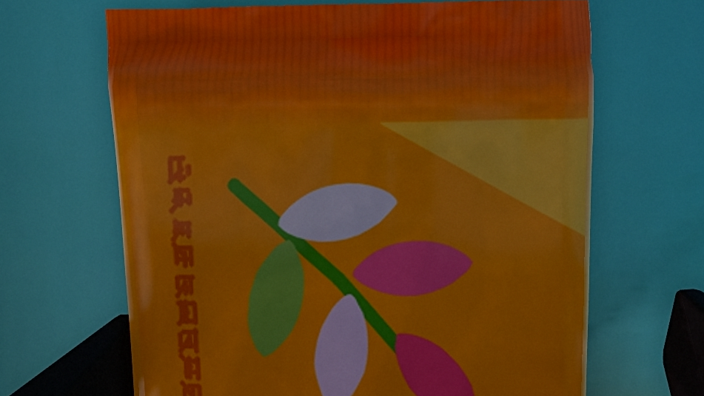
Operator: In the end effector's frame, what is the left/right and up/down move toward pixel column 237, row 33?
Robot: 23mm to the left / 42mm up
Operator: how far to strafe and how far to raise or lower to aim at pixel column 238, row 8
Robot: 23mm to the left / 45mm up
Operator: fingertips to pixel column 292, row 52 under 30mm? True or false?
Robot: False
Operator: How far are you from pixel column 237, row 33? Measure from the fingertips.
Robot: Approx. 50mm
